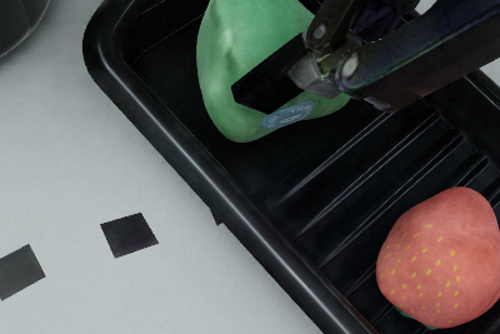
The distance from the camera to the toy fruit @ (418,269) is 218 mm.
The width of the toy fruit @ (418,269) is 51 mm.
